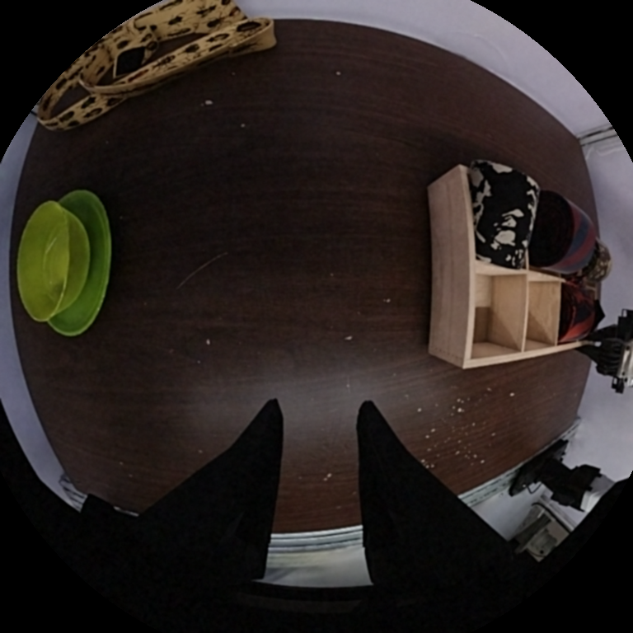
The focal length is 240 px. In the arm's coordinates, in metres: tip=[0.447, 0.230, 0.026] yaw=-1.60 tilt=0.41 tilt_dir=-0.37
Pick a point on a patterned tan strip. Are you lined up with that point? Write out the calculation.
Patterned tan strip: pixel (254, 49)
Going straight down, the gripper lands at: (304, 343)
Error right in the image ≈ -0.056 m
Error up in the image ≈ 0.320 m
Image right, in the arm's axes = (cos(yaw), sin(yaw)) = (cos(-1.60), sin(-1.60)) = (-0.029, -1.000)
Image up, in the arm's axes = (-sin(yaw), cos(yaw)) = (1.000, -0.029)
Move = error right × image right + error up × image up = -0.056 × (-0.029, -1.000) + 0.320 × (1.000, -0.029) = (0.322, 0.047) m
New position = tip + move = (0.447, 0.230) + (0.322, 0.047) = (0.769, 0.277) m
Distance to move = √(0.322² + 0.047²) = 0.325 m
Lined up (within 0.02 m)? 0.325 ≥ 0.02, so no
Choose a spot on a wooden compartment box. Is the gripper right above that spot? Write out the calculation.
Wooden compartment box: pixel (481, 296)
Going straight down, the gripper lands at: (304, 343)
Error right in the image ≈ 0.179 m
Error up in the image ≈ 0.042 m
Image right, in the arm's axes = (cos(yaw), sin(yaw)) = (cos(-1.60), sin(-1.60)) = (-0.029, -1.000)
Image up, in the arm's axes = (-sin(yaw), cos(yaw)) = (1.000, -0.029)
Move = error right × image right + error up × image up = 0.179 × (-0.029, -1.000) + 0.042 × (1.000, -0.029) = (0.037, -0.180) m
New position = tip + move = (0.447, 0.230) + (0.037, -0.180) = (0.484, 0.050) m
Distance to move = √(0.037² + (-0.180)²) = 0.184 m
Lined up (within 0.02 m)? 0.184 ≥ 0.02, so no
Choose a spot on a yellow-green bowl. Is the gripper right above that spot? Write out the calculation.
Yellow-green bowl: pixel (57, 240)
Going straight down, the gripper lands at: (304, 343)
Error right in the image ≈ -0.273 m
Error up in the image ≈ 0.116 m
Image right, in the arm's axes = (cos(yaw), sin(yaw)) = (cos(-1.60), sin(-1.60)) = (-0.029, -1.000)
Image up, in the arm's axes = (-sin(yaw), cos(yaw)) = (1.000, -0.029)
Move = error right × image right + error up × image up = -0.273 × (-0.029, -1.000) + 0.116 × (1.000, -0.029) = (0.124, 0.270) m
New position = tip + move = (0.447, 0.230) + (0.124, 0.270) = (0.571, 0.500) m
Distance to move = √(0.124² + 0.270²) = 0.297 m
Lined up (within 0.02 m)? 0.297 ≥ 0.02, so no
